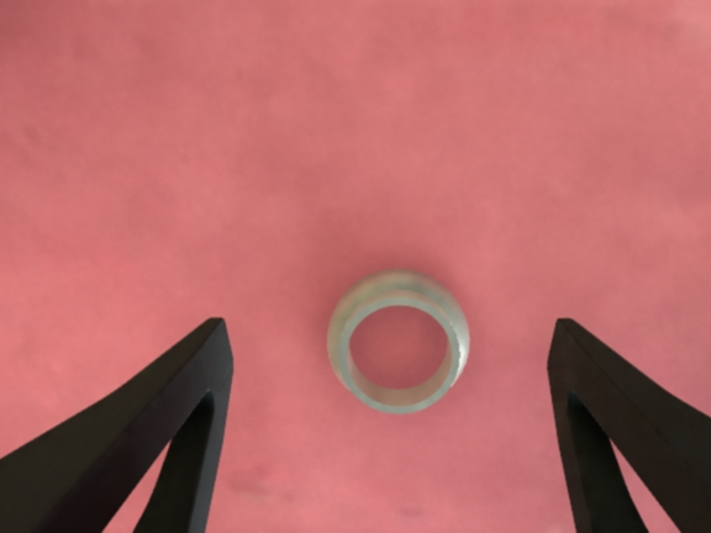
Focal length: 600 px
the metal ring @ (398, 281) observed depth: 6.0 in.
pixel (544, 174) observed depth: 6.1 in.
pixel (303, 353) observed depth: 6.6 in.
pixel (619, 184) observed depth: 6.1 in.
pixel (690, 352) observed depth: 6.4 in.
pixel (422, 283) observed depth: 6.0 in.
